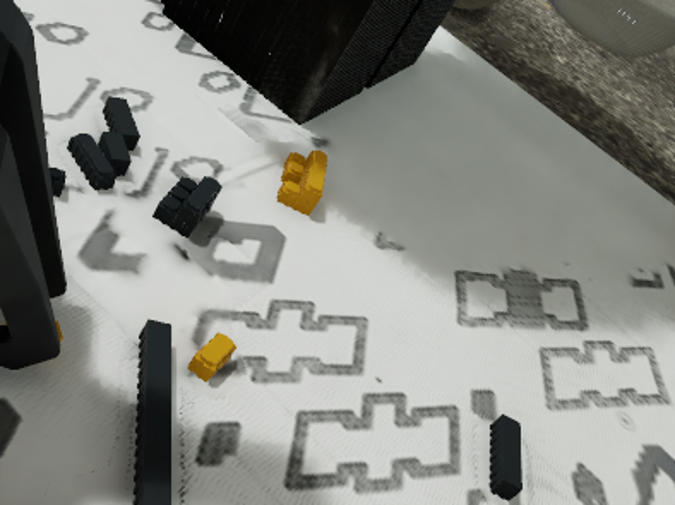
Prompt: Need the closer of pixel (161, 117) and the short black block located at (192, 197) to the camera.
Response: The short black block located at (192, 197)

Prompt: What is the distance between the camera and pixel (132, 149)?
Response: 300mm

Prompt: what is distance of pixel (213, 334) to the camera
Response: 258mm

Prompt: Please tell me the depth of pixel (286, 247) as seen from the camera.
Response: 307mm

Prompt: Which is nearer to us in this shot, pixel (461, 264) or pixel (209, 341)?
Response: Pixel (209, 341)

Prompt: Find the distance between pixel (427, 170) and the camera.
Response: 404mm

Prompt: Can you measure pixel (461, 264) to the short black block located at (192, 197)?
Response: 134mm

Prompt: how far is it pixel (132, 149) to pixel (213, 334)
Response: 85mm

